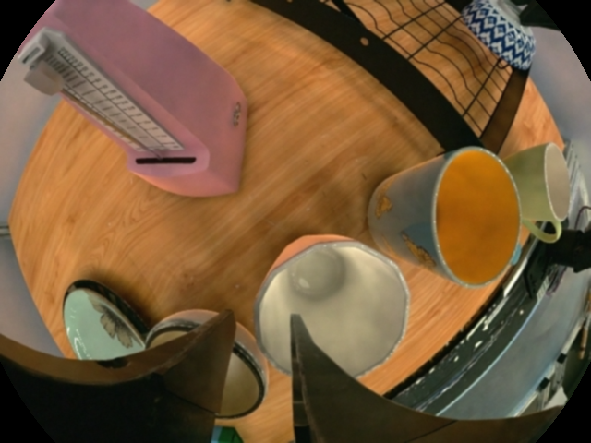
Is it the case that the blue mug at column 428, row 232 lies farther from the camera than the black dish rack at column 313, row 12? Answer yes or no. No.
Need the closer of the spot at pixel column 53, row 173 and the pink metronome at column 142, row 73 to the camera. The pink metronome at column 142, row 73.
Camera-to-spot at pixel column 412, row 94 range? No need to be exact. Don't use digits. Six inches.
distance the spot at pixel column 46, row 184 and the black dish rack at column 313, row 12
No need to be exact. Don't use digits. Nineteen inches.
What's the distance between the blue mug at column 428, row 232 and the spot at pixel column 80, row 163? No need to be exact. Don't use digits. Sixteen inches.
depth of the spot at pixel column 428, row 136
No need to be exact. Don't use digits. Eight inches.
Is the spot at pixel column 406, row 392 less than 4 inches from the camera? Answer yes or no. No.
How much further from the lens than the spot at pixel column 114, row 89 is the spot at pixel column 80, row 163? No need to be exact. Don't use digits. Six inches.
